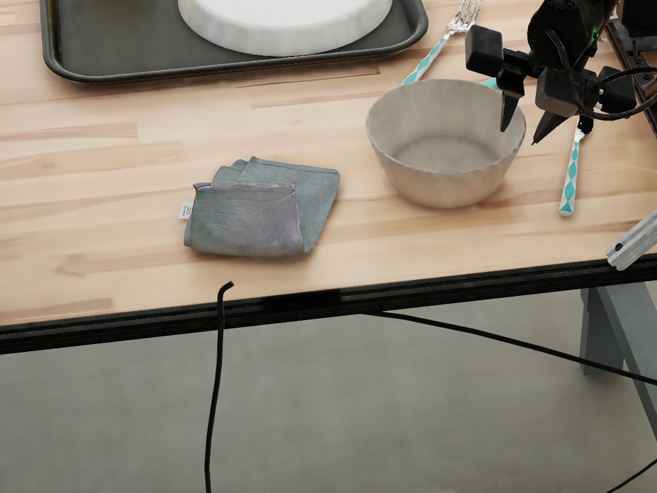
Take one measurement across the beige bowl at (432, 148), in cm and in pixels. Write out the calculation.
Actual size ≈ 16.1 cm
Edge pixels: (370, 143), (521, 143)
Size in the image = 521 − 370 = 151 px
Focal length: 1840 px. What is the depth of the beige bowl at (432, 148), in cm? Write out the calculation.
Distance = focal length × actual size / size in the image = 1840 × 16.1 / 151 = 196.2 cm
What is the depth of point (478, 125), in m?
1.996
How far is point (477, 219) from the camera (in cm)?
190.9
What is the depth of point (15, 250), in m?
1.870
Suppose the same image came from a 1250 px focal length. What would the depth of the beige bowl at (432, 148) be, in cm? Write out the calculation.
Distance = focal length × actual size / size in the image = 1250 × 16.1 / 151 = 133.3 cm
